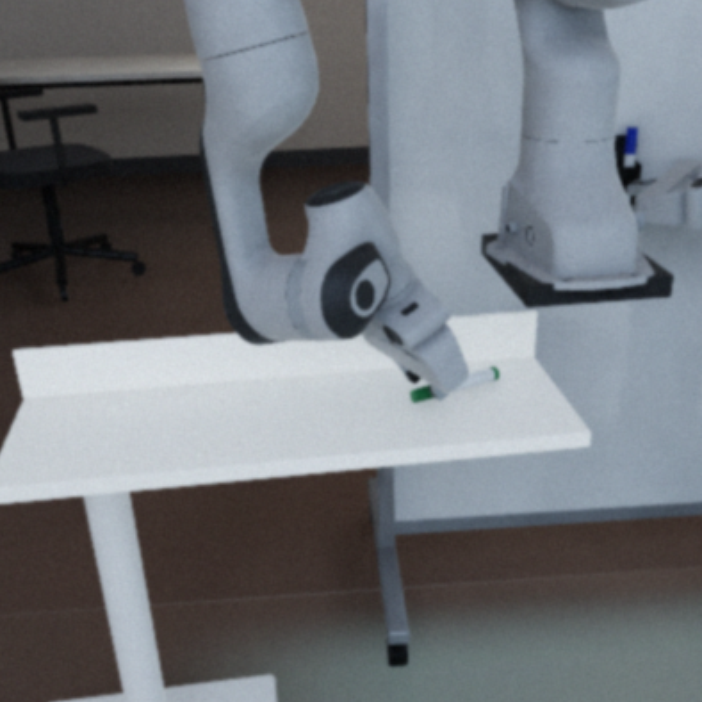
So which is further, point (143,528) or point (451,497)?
point (143,528)

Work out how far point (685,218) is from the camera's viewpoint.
1.36 m

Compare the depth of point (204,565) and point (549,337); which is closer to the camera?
point (549,337)

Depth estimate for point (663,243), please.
1.57 m

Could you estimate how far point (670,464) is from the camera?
1.76 m

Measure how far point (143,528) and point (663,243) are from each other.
1.30 m

